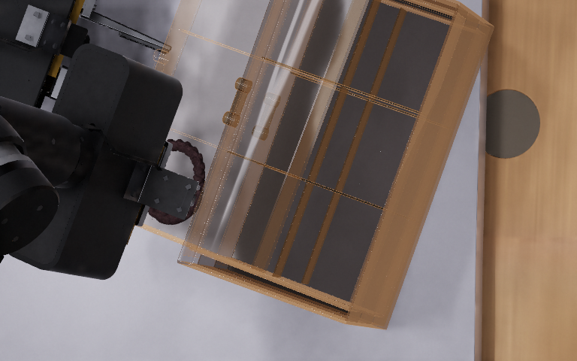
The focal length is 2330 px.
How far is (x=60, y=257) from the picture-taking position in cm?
149.4

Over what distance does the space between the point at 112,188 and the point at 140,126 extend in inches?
1.74

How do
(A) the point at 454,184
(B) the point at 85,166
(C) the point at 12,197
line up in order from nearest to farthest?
(C) the point at 12,197
(B) the point at 85,166
(A) the point at 454,184

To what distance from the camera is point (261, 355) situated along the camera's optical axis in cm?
172.0

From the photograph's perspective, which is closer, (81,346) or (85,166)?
(85,166)

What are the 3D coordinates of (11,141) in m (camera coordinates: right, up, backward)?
(-0.160, 0.023, -1.347)

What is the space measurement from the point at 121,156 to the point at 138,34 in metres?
0.222

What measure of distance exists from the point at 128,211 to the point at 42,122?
128 mm

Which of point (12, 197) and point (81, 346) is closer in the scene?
point (12, 197)

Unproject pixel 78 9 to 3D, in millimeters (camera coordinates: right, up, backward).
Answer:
(-154, 125, -1706)

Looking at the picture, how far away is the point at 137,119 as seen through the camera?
4.979 ft

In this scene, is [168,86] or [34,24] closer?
[168,86]

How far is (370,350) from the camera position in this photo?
169.4 centimetres

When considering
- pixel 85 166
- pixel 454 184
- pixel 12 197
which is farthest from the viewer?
pixel 454 184

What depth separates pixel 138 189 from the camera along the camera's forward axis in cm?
154.1

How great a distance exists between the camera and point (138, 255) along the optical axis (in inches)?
69.30

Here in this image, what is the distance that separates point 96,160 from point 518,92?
363 mm

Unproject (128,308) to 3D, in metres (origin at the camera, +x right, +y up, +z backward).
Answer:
(-0.121, -0.097, -1.758)

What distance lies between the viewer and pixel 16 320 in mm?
1787

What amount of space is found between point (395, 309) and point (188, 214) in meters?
0.166

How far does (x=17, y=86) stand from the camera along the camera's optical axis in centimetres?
169.9

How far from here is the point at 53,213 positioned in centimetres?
135.5

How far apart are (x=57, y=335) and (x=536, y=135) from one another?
39.5 cm
